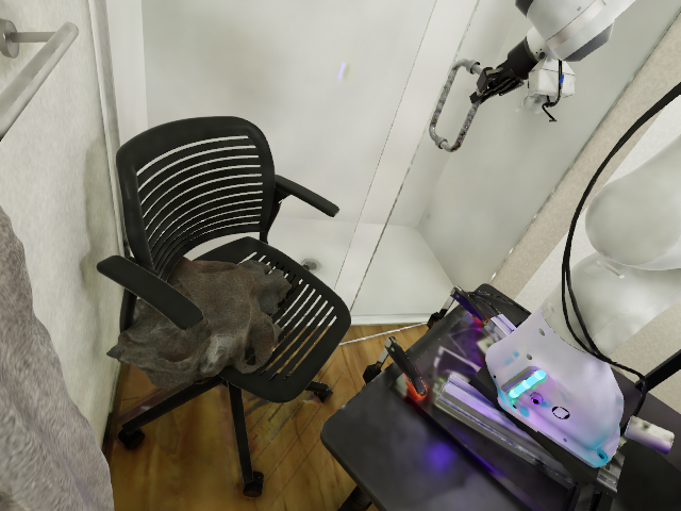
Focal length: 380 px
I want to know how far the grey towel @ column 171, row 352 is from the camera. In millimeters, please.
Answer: 845 millimetres.
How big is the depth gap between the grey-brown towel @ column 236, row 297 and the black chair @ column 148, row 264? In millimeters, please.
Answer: 133 millimetres.
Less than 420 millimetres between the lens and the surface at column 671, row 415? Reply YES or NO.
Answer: NO.
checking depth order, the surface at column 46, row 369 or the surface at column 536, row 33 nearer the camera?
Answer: The surface at column 46, row 369.
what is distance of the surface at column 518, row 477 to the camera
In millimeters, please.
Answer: 572 millimetres.
